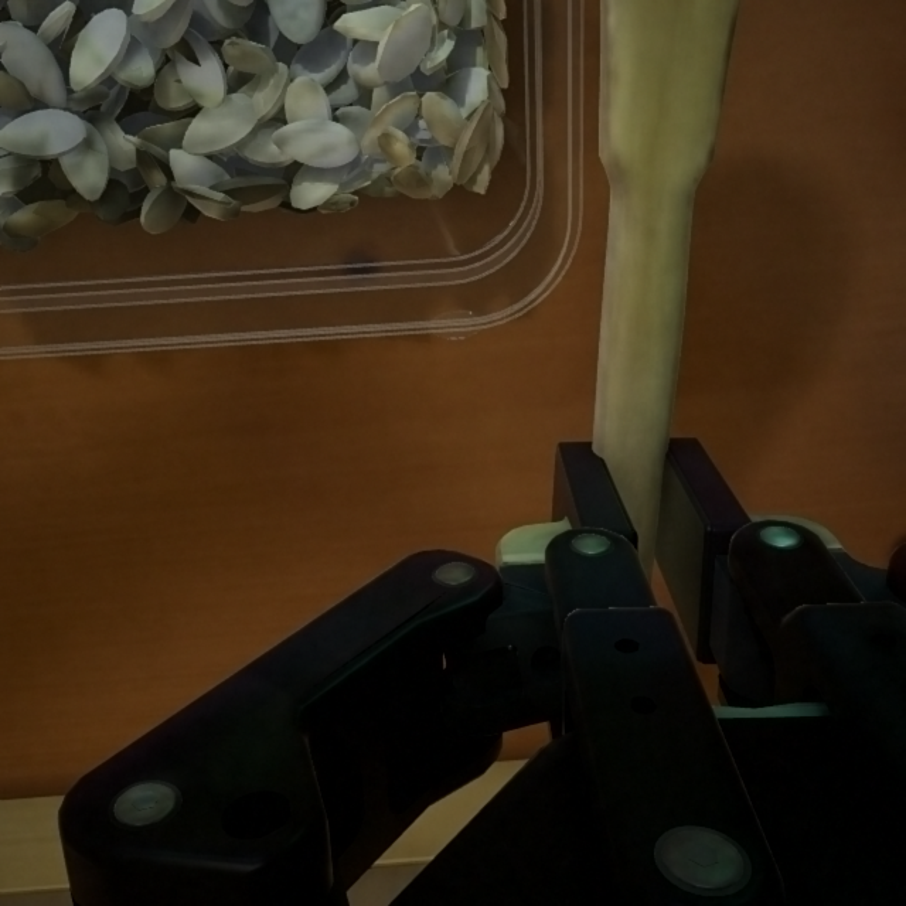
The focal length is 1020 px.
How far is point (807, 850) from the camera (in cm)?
8.3
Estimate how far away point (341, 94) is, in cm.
22.5
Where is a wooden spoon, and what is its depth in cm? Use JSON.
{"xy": [684, 94], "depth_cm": 13.0}
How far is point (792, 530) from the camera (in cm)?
13.0
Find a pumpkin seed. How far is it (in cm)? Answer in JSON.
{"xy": [200, 176], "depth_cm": 22.3}
